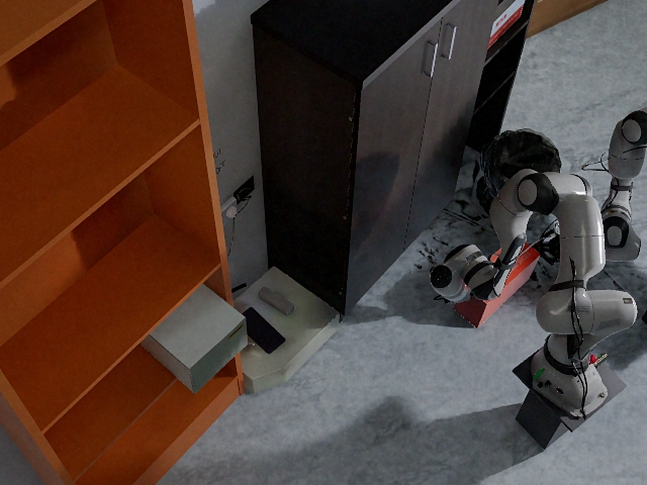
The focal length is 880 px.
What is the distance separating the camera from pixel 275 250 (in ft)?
9.683

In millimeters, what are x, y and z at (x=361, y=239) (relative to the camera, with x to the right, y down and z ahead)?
(114, -8, 2645)

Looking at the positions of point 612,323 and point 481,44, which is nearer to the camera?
point 612,323

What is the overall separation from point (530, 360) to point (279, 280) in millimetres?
882

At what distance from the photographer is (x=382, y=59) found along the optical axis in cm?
206.0

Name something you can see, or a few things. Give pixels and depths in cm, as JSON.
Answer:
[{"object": "pale flat box", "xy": [278, 298], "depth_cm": 289.2}, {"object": "dark mobile phone", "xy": [262, 330], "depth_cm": 285.4}]

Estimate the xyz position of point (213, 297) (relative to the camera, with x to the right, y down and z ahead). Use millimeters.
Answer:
(-291, 146, 2328)

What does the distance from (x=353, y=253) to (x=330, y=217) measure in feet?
0.518

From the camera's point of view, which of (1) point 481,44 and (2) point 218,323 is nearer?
(2) point 218,323

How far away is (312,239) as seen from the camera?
2.722 meters

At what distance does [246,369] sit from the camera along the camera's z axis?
9.116ft

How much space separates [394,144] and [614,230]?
2.886 feet

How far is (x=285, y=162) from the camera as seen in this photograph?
2512mm

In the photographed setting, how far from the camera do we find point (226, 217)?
259.9 cm

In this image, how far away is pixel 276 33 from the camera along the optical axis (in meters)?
2.117

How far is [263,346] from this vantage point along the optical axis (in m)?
2.824

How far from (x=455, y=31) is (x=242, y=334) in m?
0.970

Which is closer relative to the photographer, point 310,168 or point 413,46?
point 413,46
